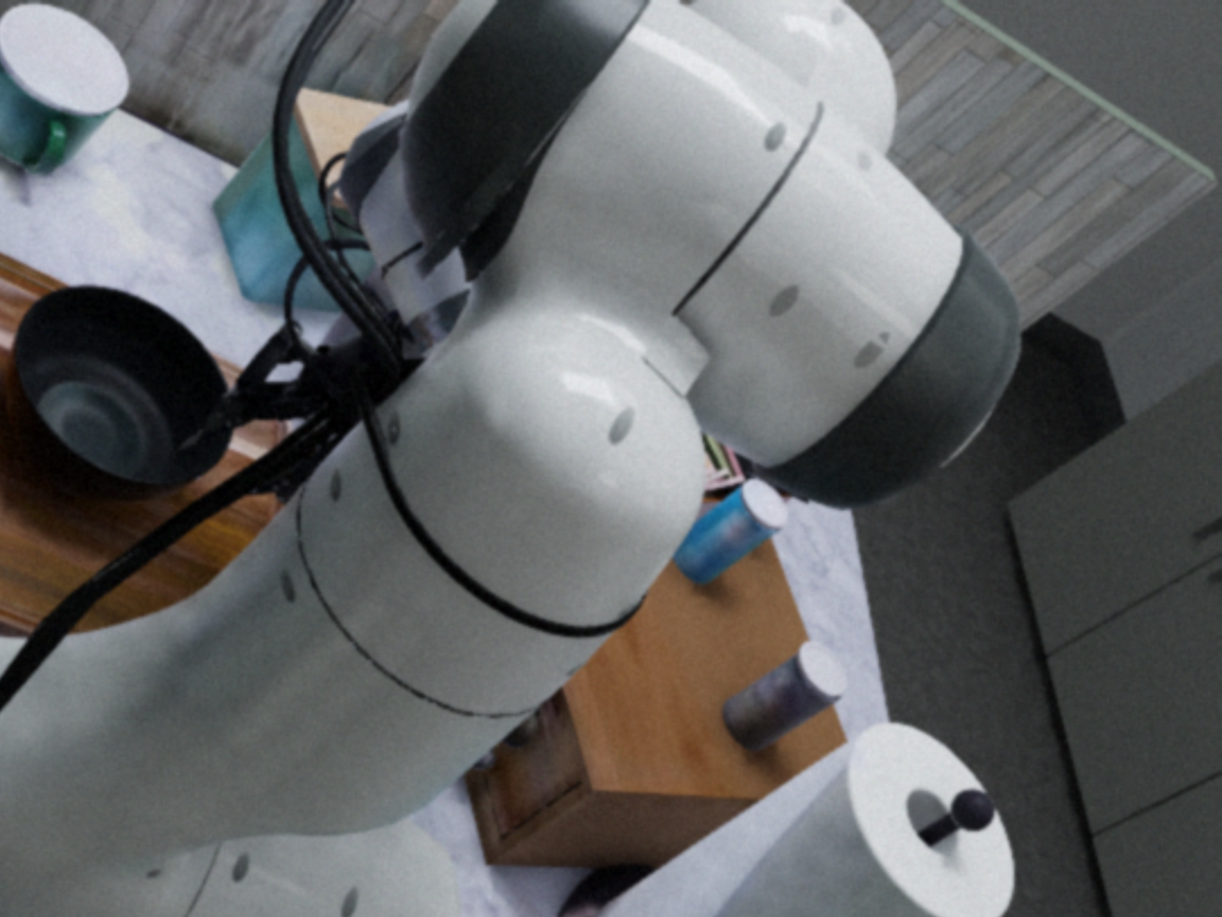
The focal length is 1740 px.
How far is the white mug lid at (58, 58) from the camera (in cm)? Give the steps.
Actual size ≈ 10.9 cm
Edge pixels: (4, 15), (117, 105)
Size in the image = √((117 - 4)² + (105 - 15)²) = 144 px
Depth = focal length · actual size / size in the image = 1740 · 10.9 / 144 = 131.7 cm
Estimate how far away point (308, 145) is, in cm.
138.7
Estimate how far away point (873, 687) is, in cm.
164.7
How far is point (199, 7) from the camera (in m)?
1.432
